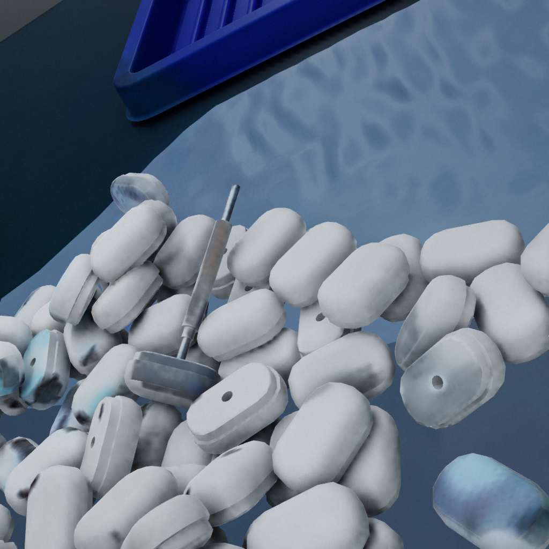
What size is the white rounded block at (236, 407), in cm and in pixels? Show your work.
True size: about 3.3 cm
Edges: (191, 438), (281, 377)
Size in pixels = sqrt((281 - 191)^2 + (438 - 377)^2) = 109 px
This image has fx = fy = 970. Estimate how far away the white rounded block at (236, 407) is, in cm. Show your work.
Depth = focal length * true size / size in pixels = 970 * 3.3 / 109 = 29.4 cm
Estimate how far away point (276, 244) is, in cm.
34.4
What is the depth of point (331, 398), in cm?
26.8
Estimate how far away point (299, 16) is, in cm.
48.6
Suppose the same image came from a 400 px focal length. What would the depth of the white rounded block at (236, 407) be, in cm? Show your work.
Depth = focal length * true size / size in pixels = 400 * 3.3 / 109 = 12.1 cm
